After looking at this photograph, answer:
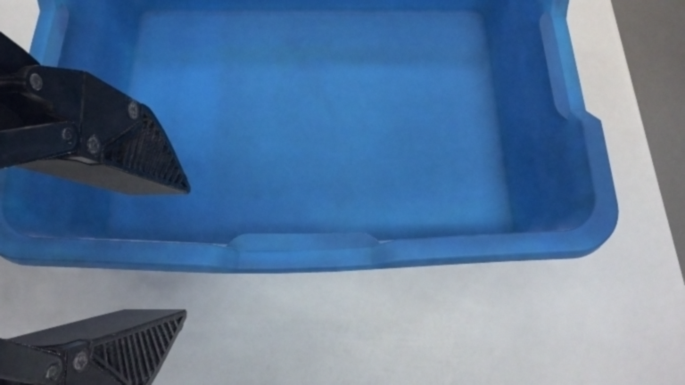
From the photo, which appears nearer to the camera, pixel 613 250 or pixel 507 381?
pixel 507 381

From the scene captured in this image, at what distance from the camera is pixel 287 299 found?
29.1 cm

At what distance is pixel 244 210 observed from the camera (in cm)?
30.8

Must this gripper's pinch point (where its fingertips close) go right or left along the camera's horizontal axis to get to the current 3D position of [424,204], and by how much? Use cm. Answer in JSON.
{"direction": "right", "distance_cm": 12.9}

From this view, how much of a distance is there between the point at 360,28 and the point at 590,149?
194 mm

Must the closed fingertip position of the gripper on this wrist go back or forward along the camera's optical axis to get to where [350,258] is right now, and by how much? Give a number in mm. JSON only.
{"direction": "forward", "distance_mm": 42}

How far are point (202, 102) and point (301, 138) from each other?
78mm

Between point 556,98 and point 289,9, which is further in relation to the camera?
point 289,9

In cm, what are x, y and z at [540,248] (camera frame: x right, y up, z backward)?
(9.6, -2.7, -22.5)

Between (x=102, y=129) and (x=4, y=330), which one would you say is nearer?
(x=102, y=129)

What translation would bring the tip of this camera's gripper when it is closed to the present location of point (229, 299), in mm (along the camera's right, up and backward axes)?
(4, -43, -100)

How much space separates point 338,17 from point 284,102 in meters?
0.086

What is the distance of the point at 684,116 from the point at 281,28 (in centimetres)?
128.3

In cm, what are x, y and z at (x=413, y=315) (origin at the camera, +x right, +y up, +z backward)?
(4.4, -7.7, -29.0)

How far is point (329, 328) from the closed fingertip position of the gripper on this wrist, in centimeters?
13.0

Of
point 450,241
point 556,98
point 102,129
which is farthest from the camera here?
point 556,98

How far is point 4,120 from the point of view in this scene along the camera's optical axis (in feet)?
0.367

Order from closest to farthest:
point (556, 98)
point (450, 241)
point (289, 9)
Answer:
point (450, 241) < point (556, 98) < point (289, 9)

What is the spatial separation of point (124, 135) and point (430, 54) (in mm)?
265

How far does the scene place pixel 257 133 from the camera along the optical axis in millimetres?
328

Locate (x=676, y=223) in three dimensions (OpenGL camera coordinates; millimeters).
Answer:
(804, -74, -1118)

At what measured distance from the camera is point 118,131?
139 millimetres

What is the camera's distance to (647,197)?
32.1 centimetres

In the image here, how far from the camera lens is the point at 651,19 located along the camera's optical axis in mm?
1328

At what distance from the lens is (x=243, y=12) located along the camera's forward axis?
1.187 ft

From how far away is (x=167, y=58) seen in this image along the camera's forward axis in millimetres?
347

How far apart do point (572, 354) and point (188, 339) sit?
23.4 cm
